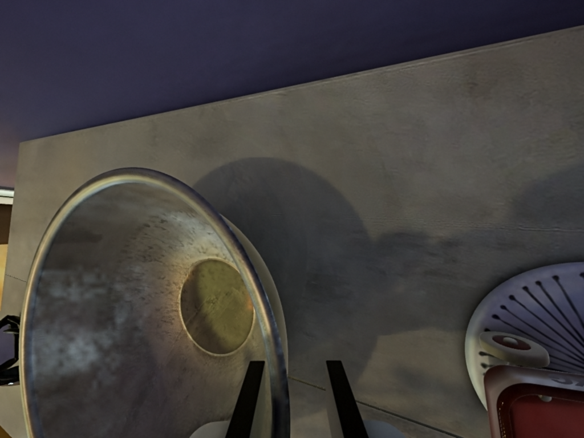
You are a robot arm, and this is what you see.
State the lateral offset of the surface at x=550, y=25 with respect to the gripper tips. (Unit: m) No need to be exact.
0.16 right

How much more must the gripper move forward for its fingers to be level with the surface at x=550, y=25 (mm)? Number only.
18

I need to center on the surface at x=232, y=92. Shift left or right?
left

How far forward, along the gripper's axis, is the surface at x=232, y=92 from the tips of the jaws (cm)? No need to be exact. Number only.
9

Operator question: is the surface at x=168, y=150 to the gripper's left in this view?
yes

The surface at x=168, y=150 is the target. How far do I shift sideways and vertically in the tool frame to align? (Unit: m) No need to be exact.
0.13 left, then 0.15 up

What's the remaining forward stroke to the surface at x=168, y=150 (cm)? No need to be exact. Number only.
10

